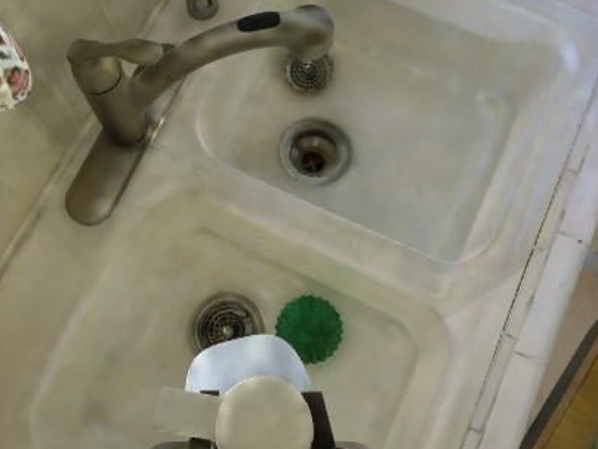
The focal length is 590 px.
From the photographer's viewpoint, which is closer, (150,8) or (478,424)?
(478,424)

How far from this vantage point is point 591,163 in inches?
29.75

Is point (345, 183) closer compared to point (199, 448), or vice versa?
point (199, 448)

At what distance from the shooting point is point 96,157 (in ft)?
2.312

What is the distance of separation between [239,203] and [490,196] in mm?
374

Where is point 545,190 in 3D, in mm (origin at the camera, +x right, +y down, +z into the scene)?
(300, -42, 741)

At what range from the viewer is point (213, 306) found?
2.937 feet

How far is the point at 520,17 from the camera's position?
0.814 metres

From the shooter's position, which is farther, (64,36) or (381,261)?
(381,261)

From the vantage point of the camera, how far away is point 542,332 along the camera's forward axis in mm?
701

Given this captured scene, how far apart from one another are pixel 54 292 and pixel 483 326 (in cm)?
50.1

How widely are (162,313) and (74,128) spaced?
0.313 meters

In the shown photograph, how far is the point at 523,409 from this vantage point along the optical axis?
2.228 ft

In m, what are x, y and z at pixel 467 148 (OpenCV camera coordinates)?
(0.268, -0.122, 0.960)

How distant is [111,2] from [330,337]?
522mm

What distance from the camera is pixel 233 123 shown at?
3.044 feet

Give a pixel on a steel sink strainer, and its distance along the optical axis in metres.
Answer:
[310,74], 0.964 metres

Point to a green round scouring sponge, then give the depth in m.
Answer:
[321,326], 0.839 m

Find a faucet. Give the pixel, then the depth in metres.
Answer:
(242, 34), 0.547 metres

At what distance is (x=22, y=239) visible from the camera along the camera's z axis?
0.685 metres
